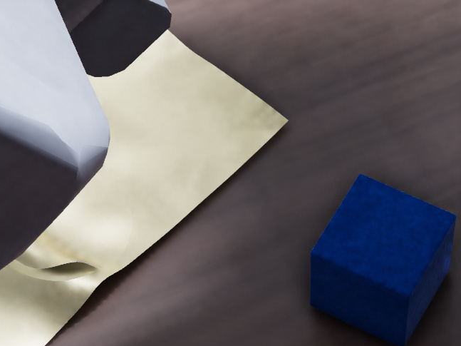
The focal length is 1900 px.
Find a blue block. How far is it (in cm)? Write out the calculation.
Pixel: (385, 282)
Edge pixels: (350, 323), (410, 195)
Size in pixels = √((410 − 350)² + (323 − 195)²) = 141 px
Actual size ≈ 3.4 cm
Distance = focal length × actual size / size in pixels = 1900 × 3.4 / 141 = 45.8 cm
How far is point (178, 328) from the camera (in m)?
0.456
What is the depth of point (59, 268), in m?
0.459
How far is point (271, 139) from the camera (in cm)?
48.2
